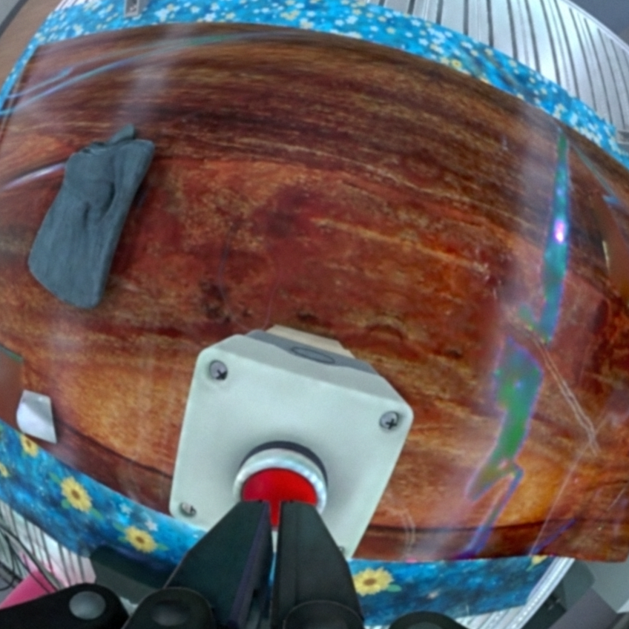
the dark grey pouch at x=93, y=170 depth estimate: 0.264 m.
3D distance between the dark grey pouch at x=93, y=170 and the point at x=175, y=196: 0.105 m.
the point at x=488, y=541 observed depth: 0.311 m.
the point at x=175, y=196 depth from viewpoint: 0.288 m.
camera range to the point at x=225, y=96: 0.284 m.
